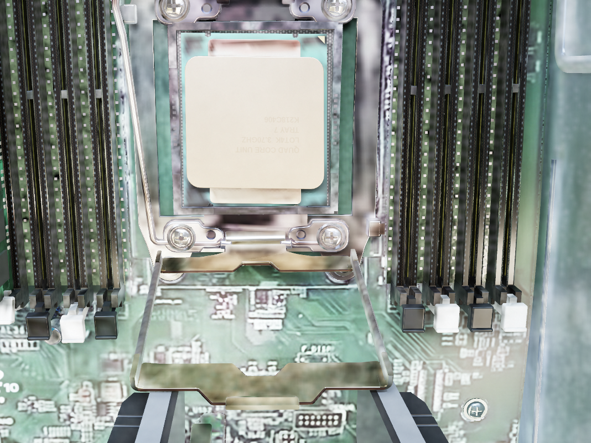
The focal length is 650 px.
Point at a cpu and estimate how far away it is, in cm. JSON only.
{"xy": [236, 115], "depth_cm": 19.9}
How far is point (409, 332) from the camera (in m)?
0.199
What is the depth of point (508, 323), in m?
0.199
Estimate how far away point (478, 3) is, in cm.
19.3
